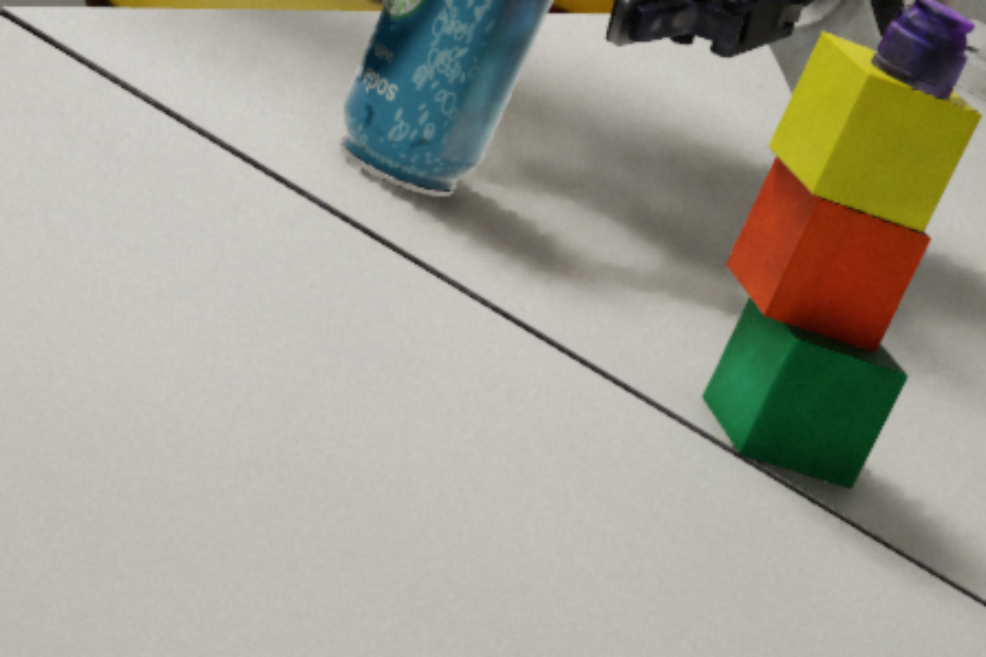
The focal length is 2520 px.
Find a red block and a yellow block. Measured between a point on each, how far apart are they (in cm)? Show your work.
Red block: at (817, 261), depth ≈ 92.4 cm
Yellow block: at (845, 135), depth ≈ 90.5 cm
Difference in the image plane ≈ 4.6 cm
Depth difference = 92.4 - 90.5 = 1.9 cm
Total distance = sqrt(difference in the image plane^2 + depth difference^2) = sqrt(4.6^2 + 1.9^2) = 5.0 cm
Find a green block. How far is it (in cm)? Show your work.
Position in the image: (834, 413)
Edges: (717, 366), (882, 425)
Span in the image = sqrt((882 - 717)^2 + (425 - 366)^2) = 175 px
Real span ≈ 6.9 cm
Distance from the camera = focal length * real span / span in the image = 2520 * 6.9 / 175 = 99.4 cm
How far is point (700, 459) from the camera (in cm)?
91.2
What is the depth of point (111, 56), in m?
1.074
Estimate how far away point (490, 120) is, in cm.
107.3
